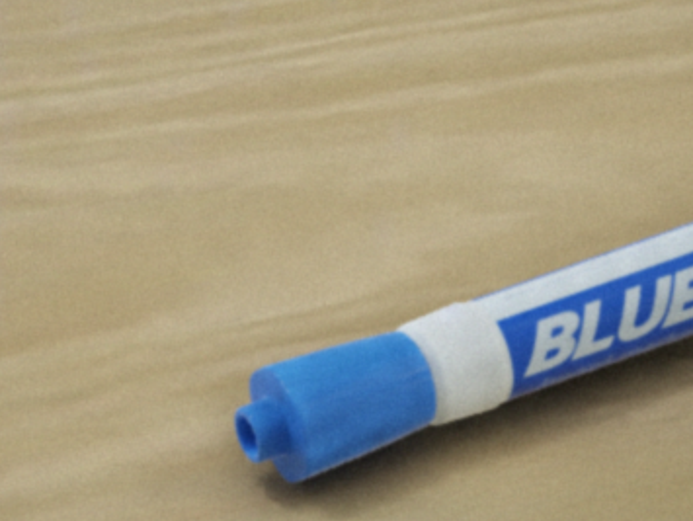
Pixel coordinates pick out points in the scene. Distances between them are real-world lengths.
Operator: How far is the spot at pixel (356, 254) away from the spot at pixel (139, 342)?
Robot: 42 mm.
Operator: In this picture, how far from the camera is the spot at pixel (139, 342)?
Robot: 456 mm.
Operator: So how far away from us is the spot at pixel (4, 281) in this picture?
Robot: 468 mm.
